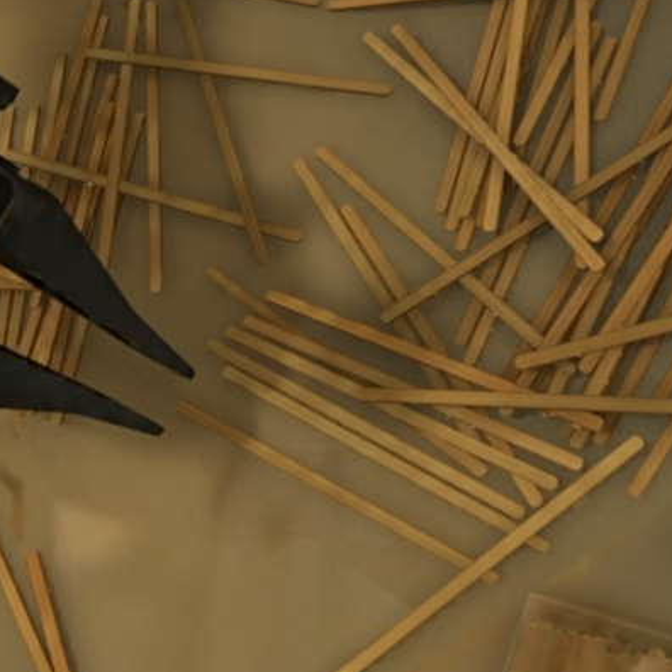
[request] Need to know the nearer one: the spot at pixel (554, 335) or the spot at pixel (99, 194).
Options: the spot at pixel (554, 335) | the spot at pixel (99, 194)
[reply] the spot at pixel (554, 335)
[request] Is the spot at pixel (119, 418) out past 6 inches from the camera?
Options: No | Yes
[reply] Yes
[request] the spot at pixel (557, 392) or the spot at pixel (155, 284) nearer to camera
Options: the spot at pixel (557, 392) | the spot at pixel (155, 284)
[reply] the spot at pixel (557, 392)
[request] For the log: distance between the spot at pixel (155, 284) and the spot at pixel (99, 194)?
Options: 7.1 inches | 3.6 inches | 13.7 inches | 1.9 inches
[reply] 1.9 inches
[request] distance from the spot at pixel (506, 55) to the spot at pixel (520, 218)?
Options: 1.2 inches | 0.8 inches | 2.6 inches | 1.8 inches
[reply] 2.6 inches
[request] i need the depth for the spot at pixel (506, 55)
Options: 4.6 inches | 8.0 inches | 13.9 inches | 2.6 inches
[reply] 13.9 inches
